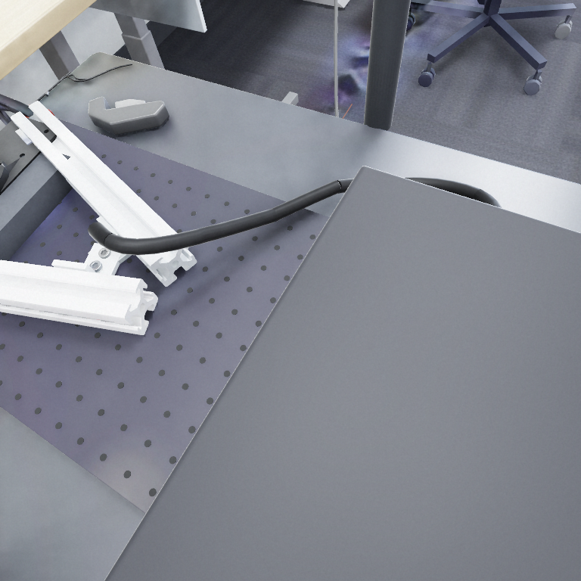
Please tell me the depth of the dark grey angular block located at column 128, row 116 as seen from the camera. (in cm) The depth is 50.9 cm.
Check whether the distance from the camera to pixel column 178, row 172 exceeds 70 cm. no
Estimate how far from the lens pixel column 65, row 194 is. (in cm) It's about 46.5 cm away.
